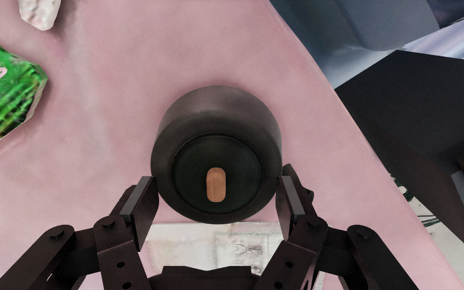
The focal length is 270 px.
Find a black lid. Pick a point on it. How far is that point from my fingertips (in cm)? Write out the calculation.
Where the fingertips would meet: at (217, 189), depth ≈ 15.9 cm
Black lid: at (200, 170), depth ≈ 16.7 cm
Forward = object depth - fingertip depth = 16.7 - 15.9 = 0.8 cm
Right of the fingertips ≈ -1.1 cm
Down from the fingertips ≈ -1.0 cm
Straight-line distance = √(forward² + right² + down²) = √(0.8² + (-1.1)² + (-1.0)²) = 1.7 cm
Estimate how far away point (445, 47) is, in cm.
51.2
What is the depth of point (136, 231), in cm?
12.4
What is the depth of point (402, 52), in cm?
48.6
